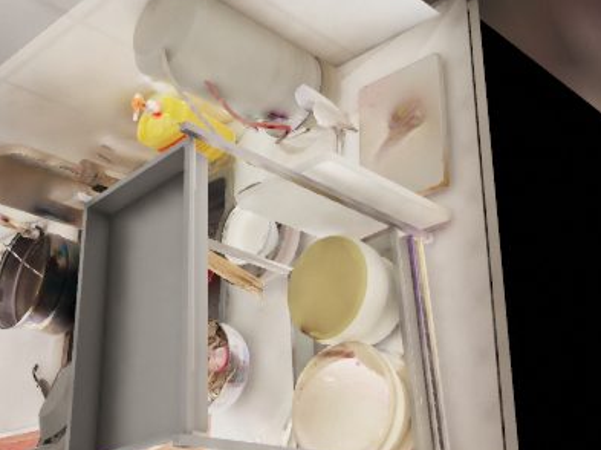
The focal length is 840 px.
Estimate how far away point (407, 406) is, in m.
1.238
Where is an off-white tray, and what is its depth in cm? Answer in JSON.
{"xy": [404, 146], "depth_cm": 148.5}
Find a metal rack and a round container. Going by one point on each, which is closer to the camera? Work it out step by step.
Metal rack: pixel (152, 320), depth ≈ 106.5 cm
Round container: pixel (355, 291), depth ≈ 124.3 cm
Depths: 106.5 < 124.3
Closer: metal rack
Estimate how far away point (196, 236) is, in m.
1.023
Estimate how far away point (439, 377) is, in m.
1.268
